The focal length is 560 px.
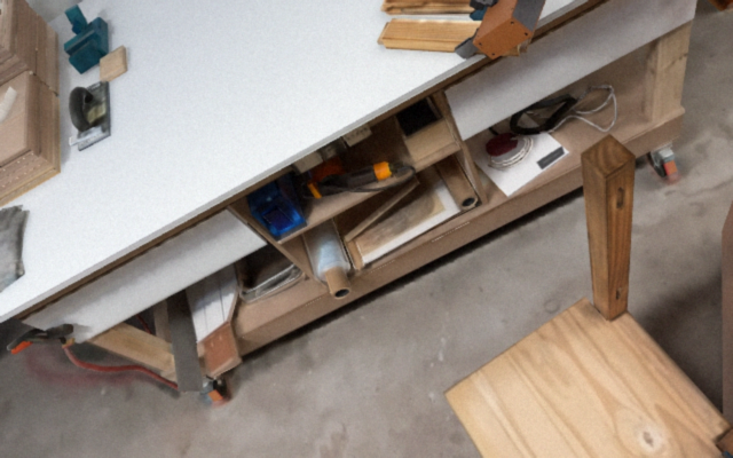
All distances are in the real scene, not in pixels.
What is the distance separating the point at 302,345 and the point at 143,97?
0.926 m

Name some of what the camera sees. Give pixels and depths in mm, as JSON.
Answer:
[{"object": "black hand sander", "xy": [87, 110], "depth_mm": 1306}, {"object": "wooden rail", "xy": [427, 37], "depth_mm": 990}, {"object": "brown wooden post", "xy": [609, 180], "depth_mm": 660}]

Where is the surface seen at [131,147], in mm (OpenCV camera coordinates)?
(-499, -173, 1196)

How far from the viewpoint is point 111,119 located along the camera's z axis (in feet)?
4.163

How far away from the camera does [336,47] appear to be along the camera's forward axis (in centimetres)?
110.5

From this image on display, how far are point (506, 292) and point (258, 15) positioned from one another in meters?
1.017

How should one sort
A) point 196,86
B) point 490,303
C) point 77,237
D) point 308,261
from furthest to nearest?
point 490,303 → point 308,261 → point 196,86 → point 77,237

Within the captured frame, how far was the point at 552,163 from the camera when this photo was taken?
1502 millimetres

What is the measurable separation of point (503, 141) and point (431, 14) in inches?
23.33

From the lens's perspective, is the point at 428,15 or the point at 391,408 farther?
the point at 391,408

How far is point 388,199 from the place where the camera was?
1.525 m

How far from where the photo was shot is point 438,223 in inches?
59.96

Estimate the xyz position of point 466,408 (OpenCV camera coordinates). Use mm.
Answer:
(194, 347, 1092)

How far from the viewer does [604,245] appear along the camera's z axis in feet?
2.664

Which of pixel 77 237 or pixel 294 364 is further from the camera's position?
pixel 294 364

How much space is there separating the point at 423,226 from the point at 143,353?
0.839 metres

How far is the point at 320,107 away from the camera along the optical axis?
104.4 cm

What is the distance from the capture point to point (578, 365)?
105.3 centimetres
